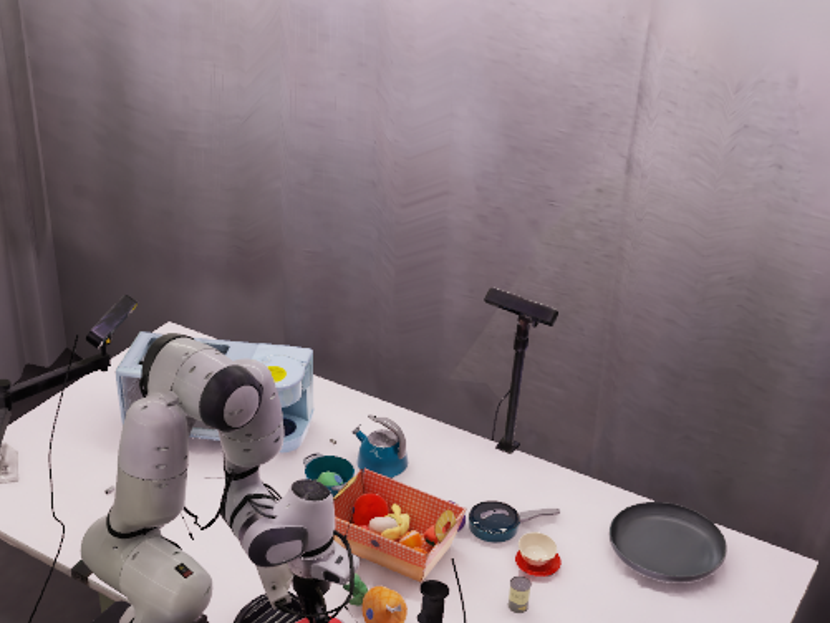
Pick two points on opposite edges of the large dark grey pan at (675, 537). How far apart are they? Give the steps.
Actual size ≈ 24.4 cm
Edge pixels: (610, 542), (725, 542)
Apparent size = 725 - 610 = 115 px
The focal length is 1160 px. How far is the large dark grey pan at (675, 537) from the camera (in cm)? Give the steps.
Depth = focal length × actual size / apparent size = 1160 × 24.4 / 115 = 246.1 cm
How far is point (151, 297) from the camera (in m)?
3.99
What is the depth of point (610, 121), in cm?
283.5
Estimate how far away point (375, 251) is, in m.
3.40
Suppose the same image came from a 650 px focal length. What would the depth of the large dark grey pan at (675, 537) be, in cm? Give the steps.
Depth = focal length × actual size / apparent size = 650 × 24.4 / 115 = 137.9 cm
